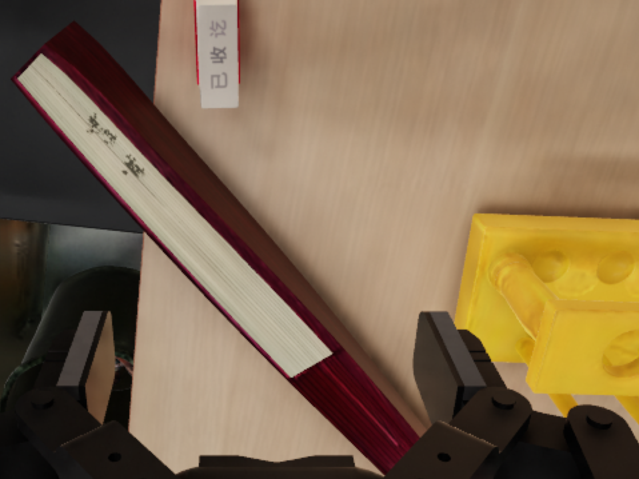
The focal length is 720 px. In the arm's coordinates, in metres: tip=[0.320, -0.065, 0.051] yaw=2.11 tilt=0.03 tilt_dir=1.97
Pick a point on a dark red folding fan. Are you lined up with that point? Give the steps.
Dark red folding fan: at (135, 142)
Spot straight below the gripper: (244, 171)
Offset right in the image ~ -0.045 m
Offset up in the image ~ 0.022 m
Image right, in the arm's axes = (cos(yaw), sin(yaw)) = (cos(2.11), sin(2.11)) = (-0.513, 0.858)
Image up, in the arm's axes = (-sin(yaw), cos(yaw)) = (-0.858, -0.513)
Move = offset right * image right + offset up * image up = -0.045 * (-0.513, 0.858) + 0.022 * (-0.858, -0.513) = (0.004, -0.050) m
New position = tip + move = (0.320, -0.065) + (0.004, -0.050) = (0.324, -0.115) m
Length of the move = sqrt(0.004**2 + (-0.050)**2) = 0.050 m
Lined up (within 0.02 m)? 0.050 >= 0.02, so no
